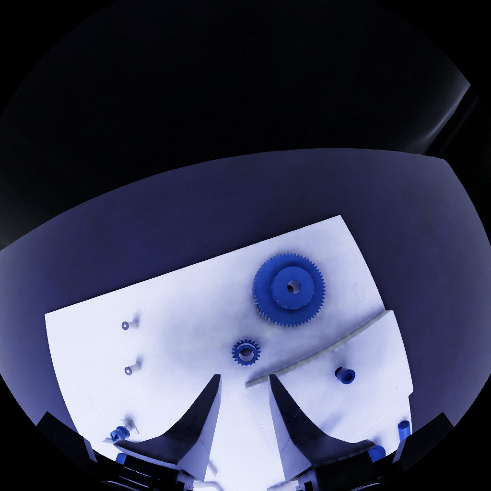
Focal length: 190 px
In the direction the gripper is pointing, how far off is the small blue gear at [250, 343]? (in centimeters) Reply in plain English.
3.0 cm from the fingertips.
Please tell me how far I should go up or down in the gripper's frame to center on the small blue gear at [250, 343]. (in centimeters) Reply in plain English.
Offset is 0.7 cm up.
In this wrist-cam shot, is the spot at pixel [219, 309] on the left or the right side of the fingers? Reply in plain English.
Left, I think.
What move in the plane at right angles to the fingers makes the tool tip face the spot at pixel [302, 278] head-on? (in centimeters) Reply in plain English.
Roughly 4.5 cm right and 5.2 cm up.
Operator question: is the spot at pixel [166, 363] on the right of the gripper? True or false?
False
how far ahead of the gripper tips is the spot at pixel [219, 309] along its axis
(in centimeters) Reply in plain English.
Looks like 5.4 cm.
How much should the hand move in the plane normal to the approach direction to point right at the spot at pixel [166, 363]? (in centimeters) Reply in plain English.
Shift 6.7 cm left and 1.9 cm down.
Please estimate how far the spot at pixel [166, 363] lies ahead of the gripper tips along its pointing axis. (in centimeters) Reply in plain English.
2.4 cm forward.
